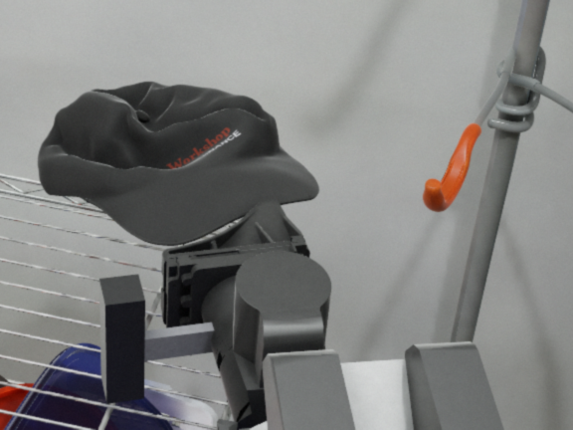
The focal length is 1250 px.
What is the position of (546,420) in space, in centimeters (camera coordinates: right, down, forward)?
(39.1, 30.9, 187.3)

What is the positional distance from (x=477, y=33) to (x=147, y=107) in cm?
53.7

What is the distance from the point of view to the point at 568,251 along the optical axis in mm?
1674

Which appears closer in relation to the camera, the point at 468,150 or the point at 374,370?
the point at 374,370

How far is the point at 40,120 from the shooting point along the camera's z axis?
5.157 ft

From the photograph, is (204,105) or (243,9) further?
(243,9)

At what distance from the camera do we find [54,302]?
69.25 inches

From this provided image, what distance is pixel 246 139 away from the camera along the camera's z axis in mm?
1005

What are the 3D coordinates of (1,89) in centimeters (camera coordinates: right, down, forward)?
(-35.0, -15.5, 154.4)

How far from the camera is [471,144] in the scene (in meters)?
1.137

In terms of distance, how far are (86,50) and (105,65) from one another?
3.0cm

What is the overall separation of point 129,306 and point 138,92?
1.188ft

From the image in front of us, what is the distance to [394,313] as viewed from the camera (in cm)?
175.1

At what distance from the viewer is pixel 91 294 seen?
1748 millimetres

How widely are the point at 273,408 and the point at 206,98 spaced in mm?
580

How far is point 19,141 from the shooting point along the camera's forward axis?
5.224 feet

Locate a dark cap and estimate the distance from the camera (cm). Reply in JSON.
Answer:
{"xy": [197, 178], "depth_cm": 96.7}

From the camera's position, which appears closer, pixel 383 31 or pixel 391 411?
pixel 391 411
